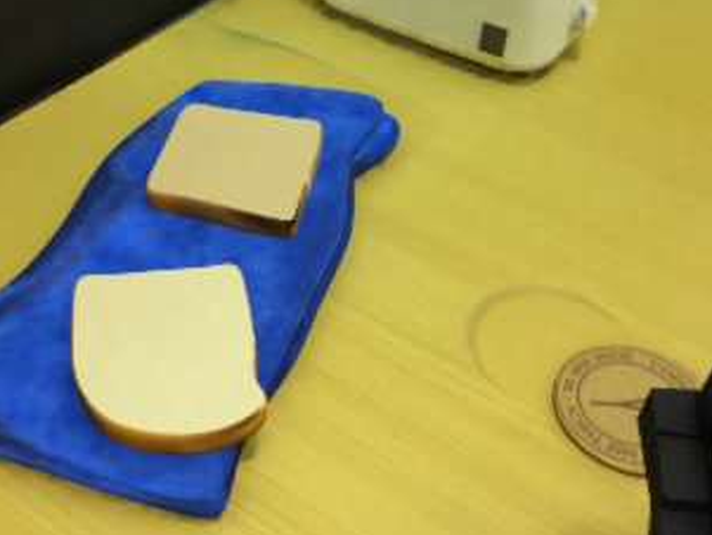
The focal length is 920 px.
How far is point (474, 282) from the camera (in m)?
0.593
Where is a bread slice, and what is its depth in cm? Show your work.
Position in the image: (169, 398)
Opposite edges: (73, 369), (255, 356)
Apparent size = √((255 - 73)² + (369 - 356)²) = 182 px
Actual size ≈ 9.6 cm
Depth = focal length × actual size / apparent size = 920 × 9.6 / 182 = 48.5 cm
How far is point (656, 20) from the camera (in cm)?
81.1
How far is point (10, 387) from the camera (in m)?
0.493
